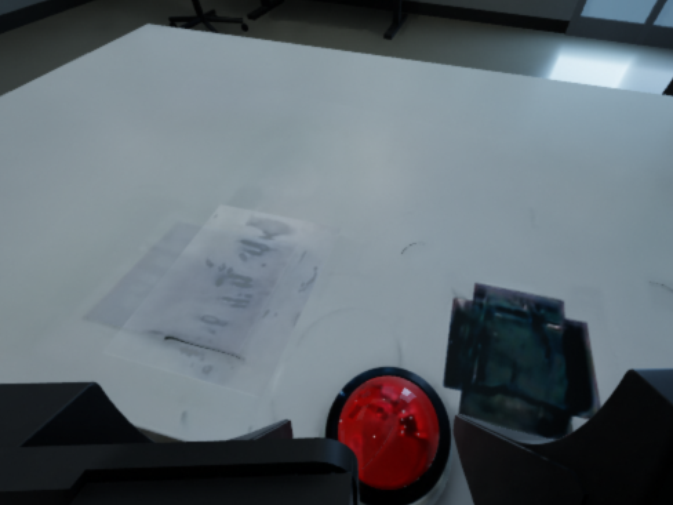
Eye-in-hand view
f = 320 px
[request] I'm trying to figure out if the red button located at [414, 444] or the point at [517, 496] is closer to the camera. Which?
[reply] point at [517, 496]
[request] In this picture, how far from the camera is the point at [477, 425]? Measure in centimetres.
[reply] 11.2
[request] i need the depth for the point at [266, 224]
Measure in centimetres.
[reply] 46.3
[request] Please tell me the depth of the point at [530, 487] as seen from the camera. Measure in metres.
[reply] 0.074
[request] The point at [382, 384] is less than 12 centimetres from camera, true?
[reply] Nope
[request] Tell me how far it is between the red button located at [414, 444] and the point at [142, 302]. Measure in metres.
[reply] 0.331
